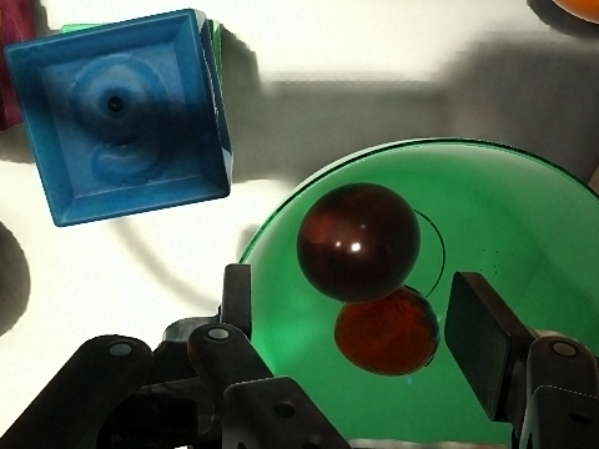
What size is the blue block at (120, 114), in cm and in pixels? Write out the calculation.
True span: about 5.4 cm
Endpoints: (103, 25), (140, 213)
Span in pixels = sqrt((140 - 103)^2 + (213 - 25)^2) = 192 px
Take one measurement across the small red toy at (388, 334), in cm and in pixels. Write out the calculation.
True span: about 4.6 cm
Endpoints: (339, 351), (437, 319)
Span in pixels = sqrt((437 - 339)^2 + (351 - 319)^2) = 103 px
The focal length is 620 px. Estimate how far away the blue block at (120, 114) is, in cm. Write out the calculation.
Distance from the camera = focal length * true span / span in pixels = 620 * 5.4 / 192 = 17.4 cm
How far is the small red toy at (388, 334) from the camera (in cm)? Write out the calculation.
Distance from the camera = focal length * true span / span in pixels = 620 * 4.6 / 103 = 27.7 cm
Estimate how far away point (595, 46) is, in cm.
27.2
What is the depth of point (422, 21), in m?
0.27
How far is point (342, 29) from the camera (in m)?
0.27
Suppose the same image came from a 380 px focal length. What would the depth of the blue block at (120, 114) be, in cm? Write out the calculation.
Distance from the camera = focal length * true span / span in pixels = 380 * 5.4 / 192 = 10.7 cm
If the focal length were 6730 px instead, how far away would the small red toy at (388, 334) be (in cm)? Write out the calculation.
Distance from the camera = focal length * true span / span in pixels = 6730 * 4.6 / 103 = 300.6 cm
